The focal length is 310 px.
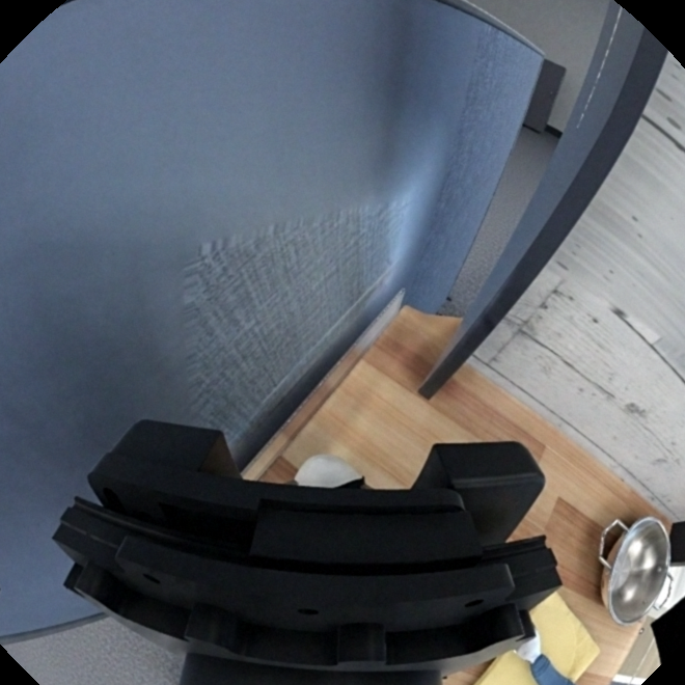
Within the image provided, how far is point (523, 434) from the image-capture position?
202 millimetres

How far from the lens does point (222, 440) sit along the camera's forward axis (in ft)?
0.163

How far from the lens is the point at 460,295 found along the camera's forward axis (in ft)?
3.446

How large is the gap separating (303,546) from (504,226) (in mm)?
1617

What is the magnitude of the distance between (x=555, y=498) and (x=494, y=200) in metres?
1.672

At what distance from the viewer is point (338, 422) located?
20.5cm

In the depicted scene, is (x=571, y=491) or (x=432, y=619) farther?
(x=571, y=491)

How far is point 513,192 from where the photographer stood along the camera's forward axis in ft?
4.935

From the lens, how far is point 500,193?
147.5cm

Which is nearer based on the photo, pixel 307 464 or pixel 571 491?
pixel 307 464

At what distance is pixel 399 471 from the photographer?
18.9cm

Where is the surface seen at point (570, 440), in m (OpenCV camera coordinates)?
(0.190, 0.079, 0.198)

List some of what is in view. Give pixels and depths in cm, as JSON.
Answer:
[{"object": "blue handled fork", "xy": [526, 647], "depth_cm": 10.3}, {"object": "silver metal pan", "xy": [635, 536], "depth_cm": 14.1}]

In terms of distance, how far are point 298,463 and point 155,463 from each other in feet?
0.534

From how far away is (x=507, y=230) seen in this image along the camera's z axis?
1.284 metres

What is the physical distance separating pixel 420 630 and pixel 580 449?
0.255 m

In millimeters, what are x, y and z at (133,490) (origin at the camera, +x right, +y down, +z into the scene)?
(-31, 22, 34)
